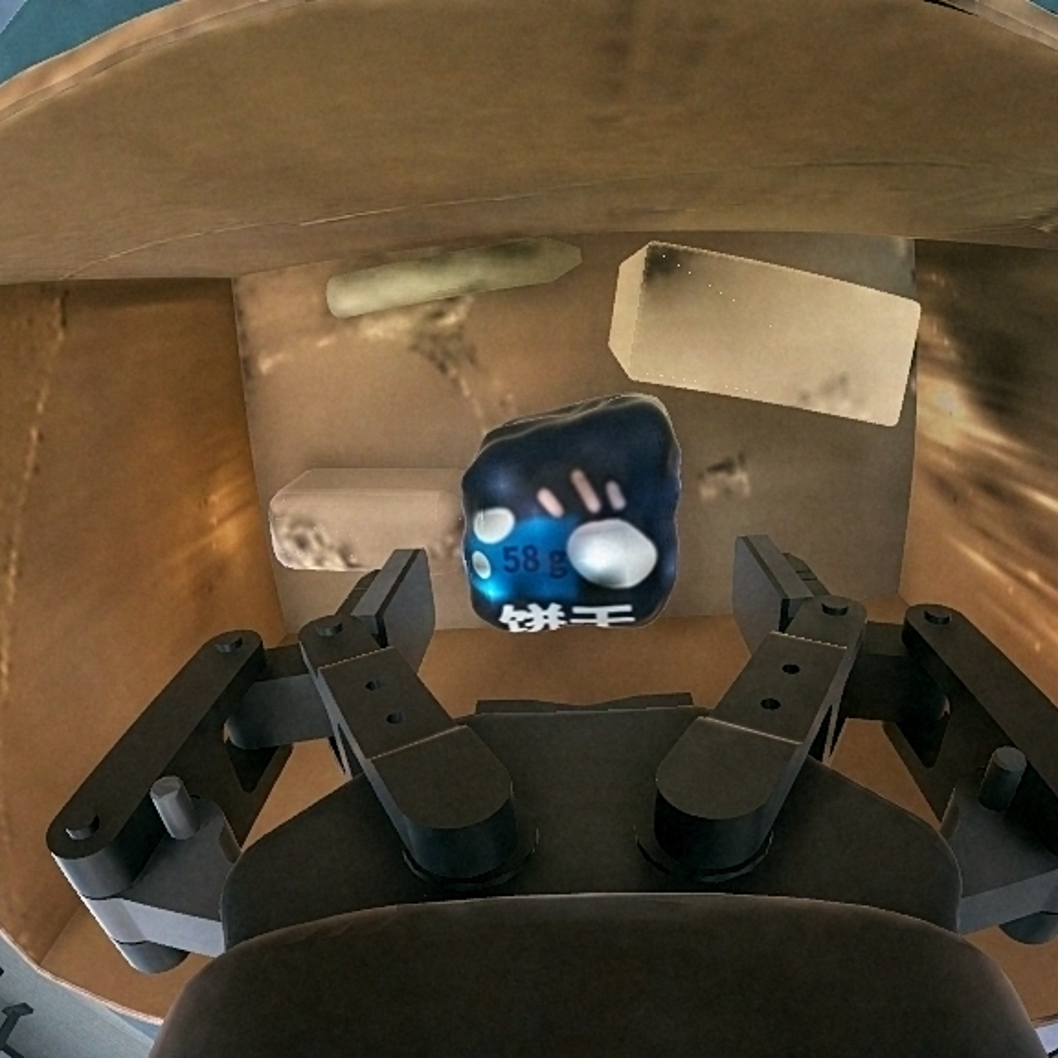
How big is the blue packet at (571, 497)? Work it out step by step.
Physical size ~ 6.0 cm
Edges: (571, 404), (571, 626)
Size in pixels = 626 - 404 = 222 px
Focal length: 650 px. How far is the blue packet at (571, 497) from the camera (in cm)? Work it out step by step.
Depth = focal length * physical size / size in pixels = 650 * 6.0 / 222 = 17.6 cm
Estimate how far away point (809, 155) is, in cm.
7.2
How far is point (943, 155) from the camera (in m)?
0.063
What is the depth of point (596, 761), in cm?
7.7
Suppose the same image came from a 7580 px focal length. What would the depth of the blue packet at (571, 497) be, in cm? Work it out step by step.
Depth = focal length * physical size / size in pixels = 7580 * 6.0 / 222 = 204.9 cm
